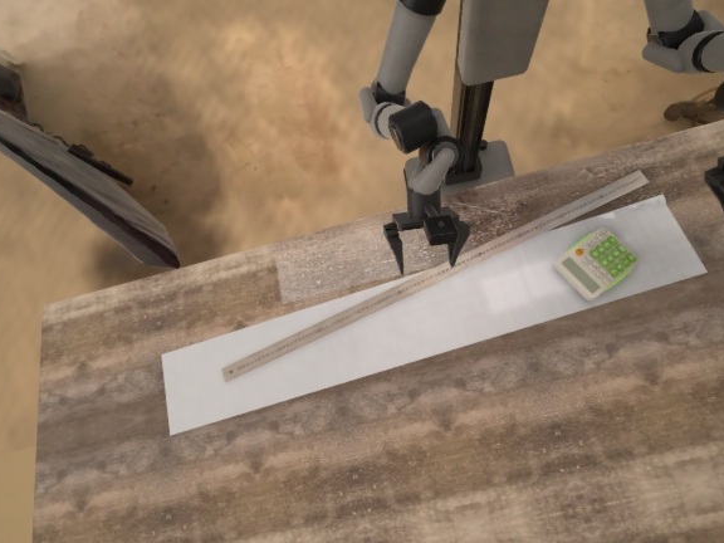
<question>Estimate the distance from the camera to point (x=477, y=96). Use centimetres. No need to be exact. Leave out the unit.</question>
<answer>123</answer>
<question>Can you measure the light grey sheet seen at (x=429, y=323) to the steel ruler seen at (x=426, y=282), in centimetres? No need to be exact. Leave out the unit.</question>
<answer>9</answer>
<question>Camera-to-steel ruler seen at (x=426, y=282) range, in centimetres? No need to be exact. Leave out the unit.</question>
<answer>88</answer>
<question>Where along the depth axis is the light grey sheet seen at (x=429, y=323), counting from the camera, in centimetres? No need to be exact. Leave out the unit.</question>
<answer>86</answer>
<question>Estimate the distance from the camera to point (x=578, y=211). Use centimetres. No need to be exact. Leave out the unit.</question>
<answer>87</answer>
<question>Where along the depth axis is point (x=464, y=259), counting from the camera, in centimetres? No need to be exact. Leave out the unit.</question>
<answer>89</answer>
